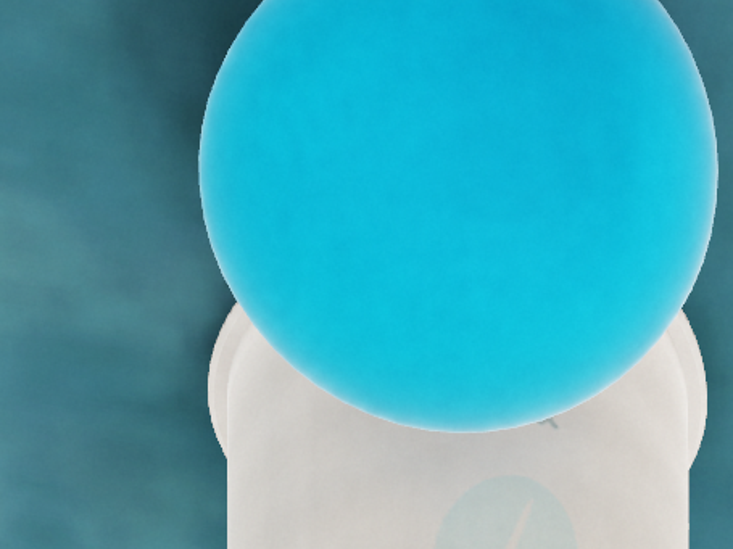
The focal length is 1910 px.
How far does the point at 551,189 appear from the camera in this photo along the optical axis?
0.667ft

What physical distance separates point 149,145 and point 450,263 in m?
0.078

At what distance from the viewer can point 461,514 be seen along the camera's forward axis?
23.3 centimetres

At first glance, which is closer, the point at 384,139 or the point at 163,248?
the point at 384,139

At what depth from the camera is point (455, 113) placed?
20.2cm

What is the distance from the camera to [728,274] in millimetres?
279

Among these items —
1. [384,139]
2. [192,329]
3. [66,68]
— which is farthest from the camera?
[192,329]

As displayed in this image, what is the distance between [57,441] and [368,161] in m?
0.119

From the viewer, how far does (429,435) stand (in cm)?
24.3

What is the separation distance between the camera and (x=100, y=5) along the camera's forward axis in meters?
0.256

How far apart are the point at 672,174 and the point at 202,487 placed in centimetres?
12.4

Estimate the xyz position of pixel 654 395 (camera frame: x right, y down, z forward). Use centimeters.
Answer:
(4.0, 1.7, 26.6)

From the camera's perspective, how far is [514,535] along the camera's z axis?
0.231m

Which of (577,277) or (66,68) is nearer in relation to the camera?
(577,277)

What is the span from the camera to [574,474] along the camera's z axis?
0.242 metres

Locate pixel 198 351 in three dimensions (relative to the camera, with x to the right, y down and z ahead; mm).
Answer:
(-26, 12, 292)
